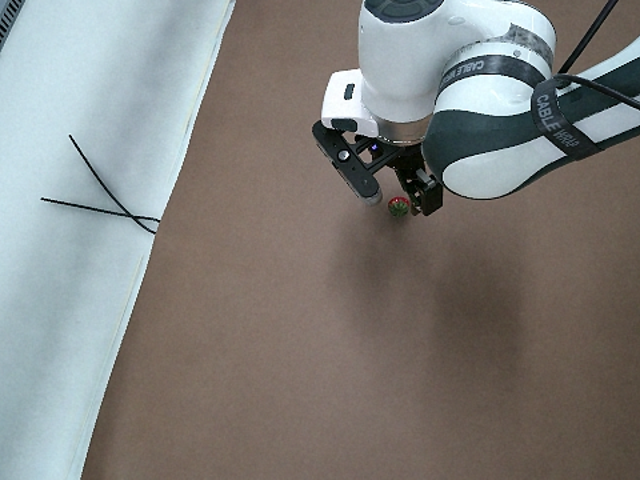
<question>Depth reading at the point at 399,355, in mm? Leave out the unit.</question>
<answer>755</answer>
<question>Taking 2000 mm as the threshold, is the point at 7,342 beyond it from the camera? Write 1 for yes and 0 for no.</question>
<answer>0</answer>
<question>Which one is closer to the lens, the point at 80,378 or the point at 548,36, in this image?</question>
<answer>point at 548,36</answer>
